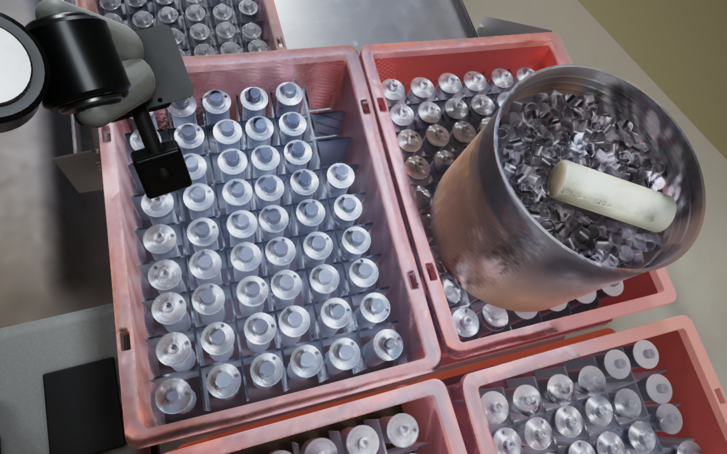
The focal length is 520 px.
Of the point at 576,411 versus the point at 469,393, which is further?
the point at 576,411

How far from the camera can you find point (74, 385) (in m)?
1.18

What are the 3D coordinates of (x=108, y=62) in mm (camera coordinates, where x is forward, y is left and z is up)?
(348, 170, 109)

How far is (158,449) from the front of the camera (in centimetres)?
125.8

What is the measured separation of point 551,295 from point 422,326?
131 millimetres

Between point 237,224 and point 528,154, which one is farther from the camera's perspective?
point 237,224

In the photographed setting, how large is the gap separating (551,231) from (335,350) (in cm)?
24.3

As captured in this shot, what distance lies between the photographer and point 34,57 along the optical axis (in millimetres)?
300

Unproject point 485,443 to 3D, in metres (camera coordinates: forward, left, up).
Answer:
(0.497, -0.116, -0.206)

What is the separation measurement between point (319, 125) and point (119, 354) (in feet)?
1.20

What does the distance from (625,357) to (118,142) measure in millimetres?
610

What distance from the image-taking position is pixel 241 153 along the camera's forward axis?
59.9 centimetres

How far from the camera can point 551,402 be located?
576 mm

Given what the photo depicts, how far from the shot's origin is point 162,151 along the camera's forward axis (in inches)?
18.14

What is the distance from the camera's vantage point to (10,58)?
0.953ft

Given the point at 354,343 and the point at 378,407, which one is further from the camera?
the point at 354,343

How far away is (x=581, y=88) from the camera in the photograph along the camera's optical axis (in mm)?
543

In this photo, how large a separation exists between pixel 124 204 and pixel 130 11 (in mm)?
537

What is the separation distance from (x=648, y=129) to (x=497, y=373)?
0.29 m

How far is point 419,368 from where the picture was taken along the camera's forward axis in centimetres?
51.0

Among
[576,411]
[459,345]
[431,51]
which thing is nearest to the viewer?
[459,345]

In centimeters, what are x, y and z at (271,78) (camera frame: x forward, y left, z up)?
(63.9, 11.3, 18.2)

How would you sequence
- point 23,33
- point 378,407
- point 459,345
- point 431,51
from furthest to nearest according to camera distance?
1. point 431,51
2. point 459,345
3. point 378,407
4. point 23,33
